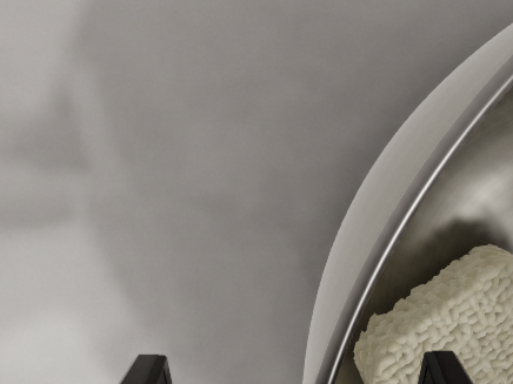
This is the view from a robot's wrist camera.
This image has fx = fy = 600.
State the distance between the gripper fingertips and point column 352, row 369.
roughly 62 mm

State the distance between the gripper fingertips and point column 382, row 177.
roughly 46 mm

